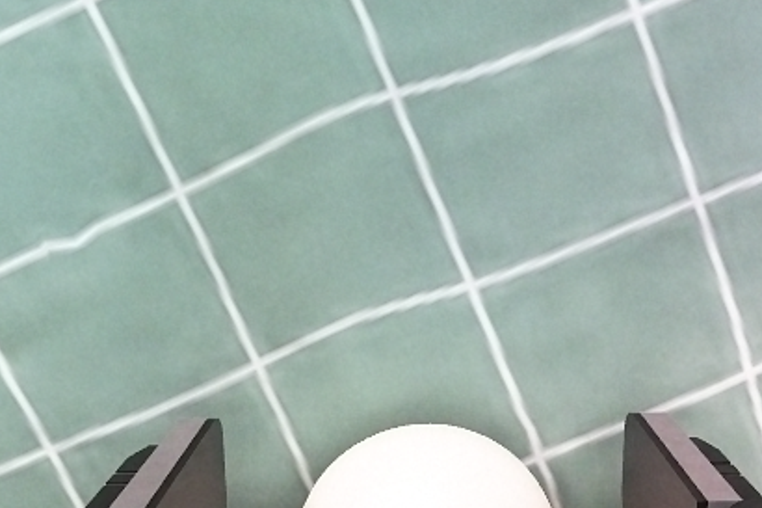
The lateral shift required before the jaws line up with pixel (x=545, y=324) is 2.5 centimetres right.
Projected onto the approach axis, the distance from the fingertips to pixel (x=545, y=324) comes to 1.0 centimetres.
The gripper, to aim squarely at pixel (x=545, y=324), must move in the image up.
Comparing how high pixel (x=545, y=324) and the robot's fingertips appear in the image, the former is higher.
